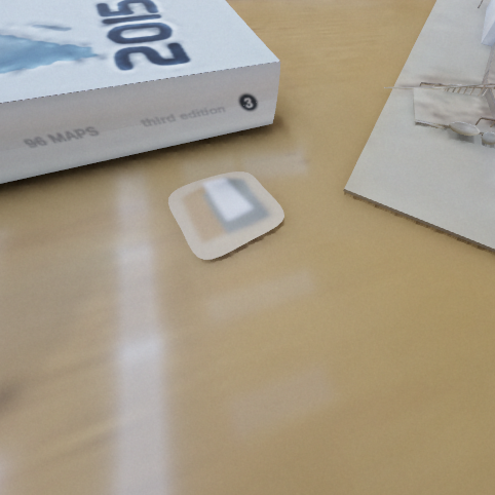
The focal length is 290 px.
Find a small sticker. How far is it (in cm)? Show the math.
Position in the image: (235, 195)
Endpoints: (181, 231), (264, 188)
Size in the image = √((264 - 181)² + (231 - 188)²) = 93 px
True size ≈ 3.5 cm
Distance = focal length × true size / size in the image = 290 × 3.5 / 93 = 10.9 cm
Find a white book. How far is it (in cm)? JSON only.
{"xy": [139, 80], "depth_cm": 10.2}
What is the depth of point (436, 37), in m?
0.23
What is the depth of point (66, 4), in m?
0.14
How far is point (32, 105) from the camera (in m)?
0.09
